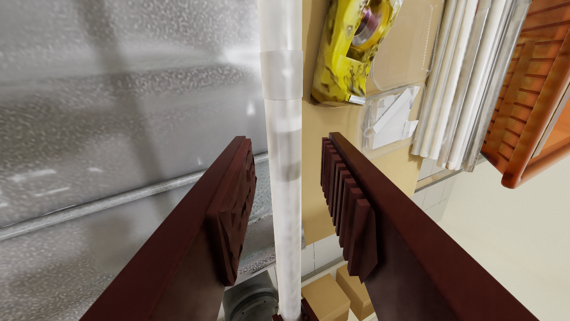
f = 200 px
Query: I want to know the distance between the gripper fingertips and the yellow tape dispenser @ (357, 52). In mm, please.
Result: 226 mm
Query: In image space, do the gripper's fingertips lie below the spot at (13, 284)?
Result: no
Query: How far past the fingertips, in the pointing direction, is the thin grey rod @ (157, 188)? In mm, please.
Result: 107 mm
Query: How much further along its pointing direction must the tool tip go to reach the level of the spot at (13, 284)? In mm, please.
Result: 55 mm
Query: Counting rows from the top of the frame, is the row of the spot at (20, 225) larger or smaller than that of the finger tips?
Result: larger
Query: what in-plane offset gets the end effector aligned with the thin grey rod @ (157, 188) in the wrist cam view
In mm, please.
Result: left by 133 mm / down by 81 mm
